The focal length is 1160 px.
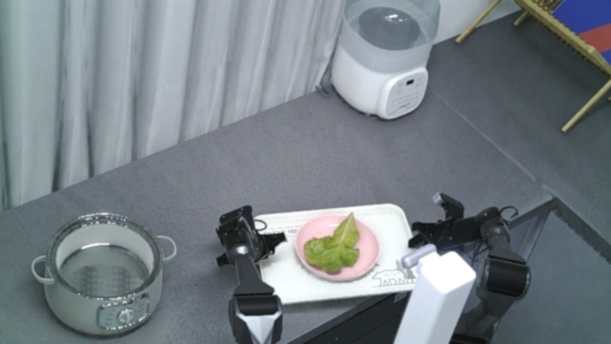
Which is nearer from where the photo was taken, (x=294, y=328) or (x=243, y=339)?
(x=243, y=339)

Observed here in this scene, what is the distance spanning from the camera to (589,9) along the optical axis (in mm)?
3290

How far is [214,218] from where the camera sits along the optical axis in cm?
277.1

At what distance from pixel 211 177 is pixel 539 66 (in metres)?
1.127

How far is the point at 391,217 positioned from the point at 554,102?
0.787 metres

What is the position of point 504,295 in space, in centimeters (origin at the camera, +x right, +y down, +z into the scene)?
(39.9, 24.8, 231.4)

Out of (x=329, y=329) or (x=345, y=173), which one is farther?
(x=345, y=173)

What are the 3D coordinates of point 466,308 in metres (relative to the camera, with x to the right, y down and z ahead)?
(0.448, 0.380, 3.214)

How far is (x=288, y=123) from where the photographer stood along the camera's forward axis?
3.059m

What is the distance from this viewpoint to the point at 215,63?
2.822m

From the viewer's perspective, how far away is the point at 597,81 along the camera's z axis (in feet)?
11.206

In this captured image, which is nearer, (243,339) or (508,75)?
(243,339)

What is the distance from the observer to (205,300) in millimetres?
2590

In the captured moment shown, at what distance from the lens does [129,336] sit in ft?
8.155

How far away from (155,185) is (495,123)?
3.232 ft

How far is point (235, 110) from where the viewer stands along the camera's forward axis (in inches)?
118.28

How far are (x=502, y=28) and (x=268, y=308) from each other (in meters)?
1.634

